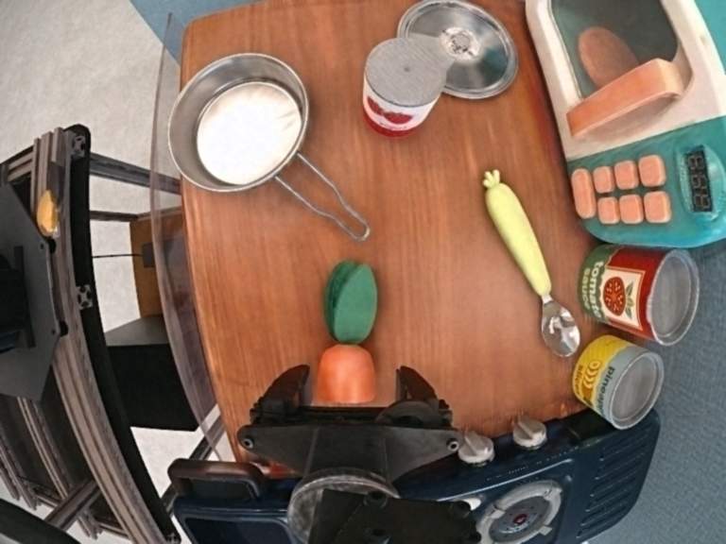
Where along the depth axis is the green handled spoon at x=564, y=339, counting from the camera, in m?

0.226

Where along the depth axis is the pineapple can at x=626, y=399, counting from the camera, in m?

0.192

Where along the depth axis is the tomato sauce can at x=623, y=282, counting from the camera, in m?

0.177

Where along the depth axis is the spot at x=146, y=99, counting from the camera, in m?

0.839

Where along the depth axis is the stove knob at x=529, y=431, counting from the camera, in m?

0.217

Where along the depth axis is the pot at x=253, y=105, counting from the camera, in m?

0.209

